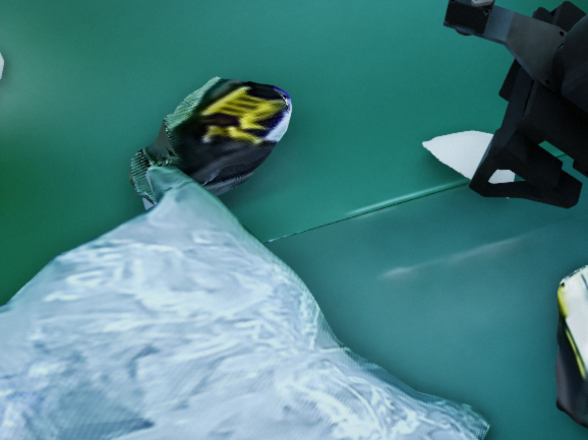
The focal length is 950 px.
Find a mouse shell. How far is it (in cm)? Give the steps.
Pixel: (214, 143)
Endpoints: (175, 111), (249, 177)
Span in the image = √((249 − 175)² + (177 − 111)²) = 99 px
Real span ≈ 7.5 cm
Depth = focal length × real span / span in the image = 950 × 7.5 / 99 = 72.0 cm
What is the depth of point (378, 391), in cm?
59.7
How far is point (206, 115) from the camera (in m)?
0.691
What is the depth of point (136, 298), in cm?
62.6
